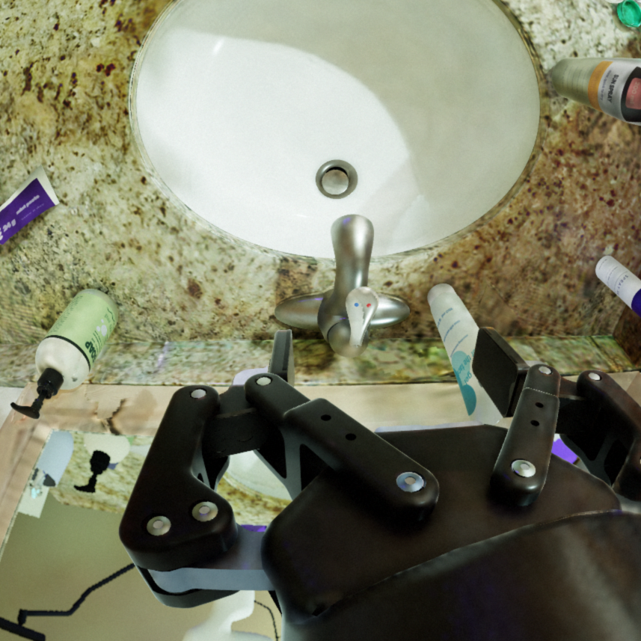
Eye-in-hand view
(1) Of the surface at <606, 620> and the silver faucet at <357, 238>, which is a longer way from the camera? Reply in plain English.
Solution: the silver faucet at <357, 238>
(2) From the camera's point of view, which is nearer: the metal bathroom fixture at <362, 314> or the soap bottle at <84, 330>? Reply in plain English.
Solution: The metal bathroom fixture is the nearer one.
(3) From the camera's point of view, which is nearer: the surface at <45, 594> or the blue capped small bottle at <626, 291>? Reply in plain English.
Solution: That would be the surface at <45, 594>.
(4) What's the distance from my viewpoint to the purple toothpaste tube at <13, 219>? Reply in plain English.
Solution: About 35.0 cm.
